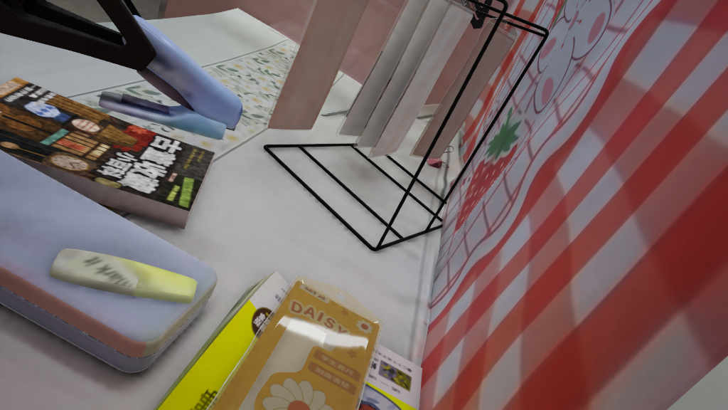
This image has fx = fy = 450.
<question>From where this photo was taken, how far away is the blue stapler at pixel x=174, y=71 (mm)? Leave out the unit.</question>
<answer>267</answer>
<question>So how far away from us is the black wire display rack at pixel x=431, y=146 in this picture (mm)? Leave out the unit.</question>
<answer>465</answer>
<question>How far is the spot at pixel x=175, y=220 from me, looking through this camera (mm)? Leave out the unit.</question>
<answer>390</answer>
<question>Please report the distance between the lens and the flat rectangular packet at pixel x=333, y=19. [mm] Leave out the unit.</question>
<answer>513</answer>
